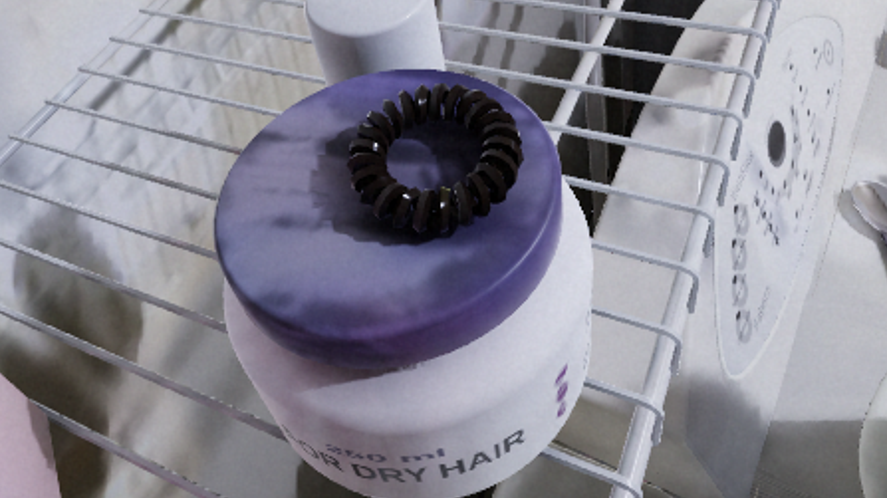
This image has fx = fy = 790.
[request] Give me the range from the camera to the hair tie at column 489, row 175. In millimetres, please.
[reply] About 182 mm.
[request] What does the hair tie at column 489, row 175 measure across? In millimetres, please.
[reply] About 41 mm.
